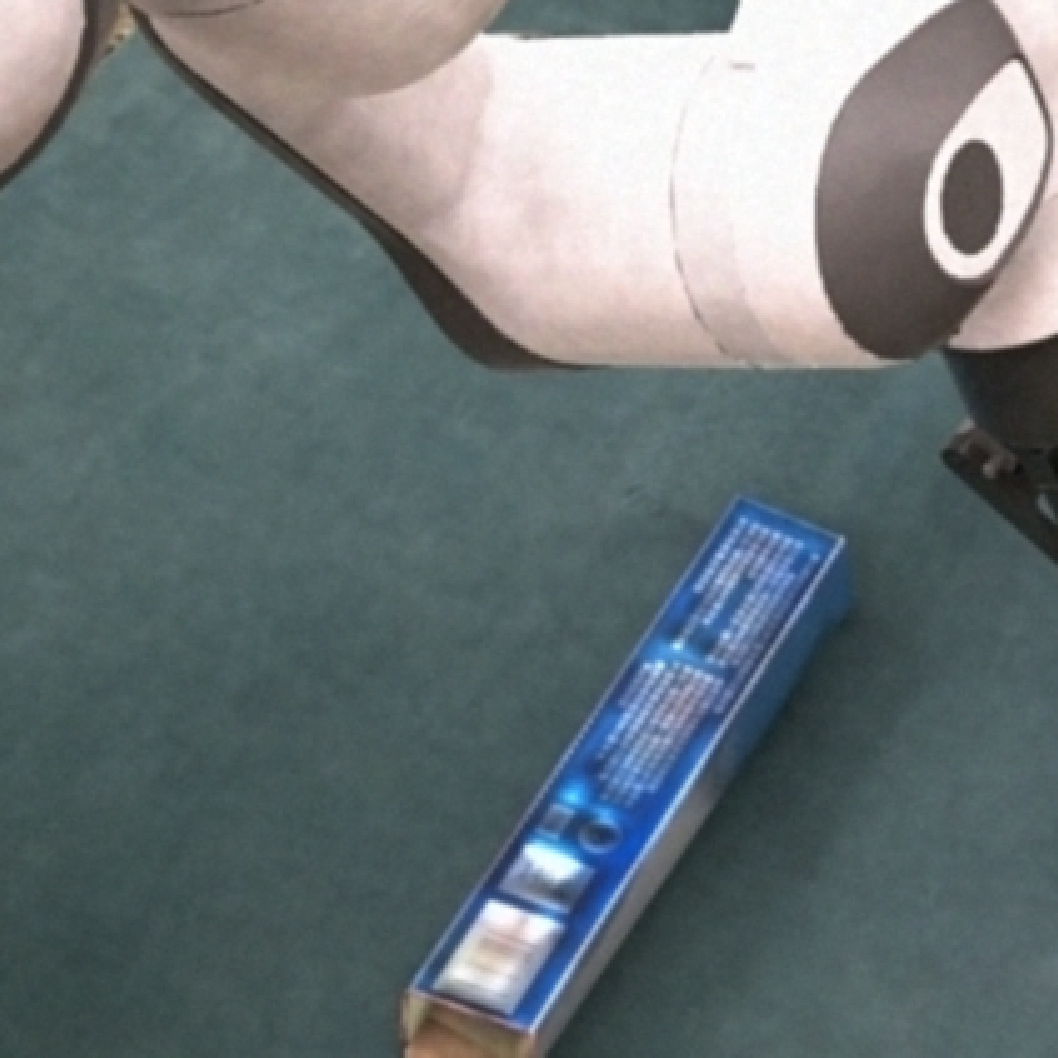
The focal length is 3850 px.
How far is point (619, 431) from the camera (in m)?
1.489
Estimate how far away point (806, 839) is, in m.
1.356
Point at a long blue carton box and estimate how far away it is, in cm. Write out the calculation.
Pixel: (699, 641)
Edge pixels: (562, 755), (689, 840)
Size in pixels = √((689 - 562)² + (840 - 755)²) = 153 px
True size ≈ 5.5 cm
Depth = focal length × true size / size in pixels = 3850 × 5.5 / 153 = 138.4 cm
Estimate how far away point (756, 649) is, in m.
1.363
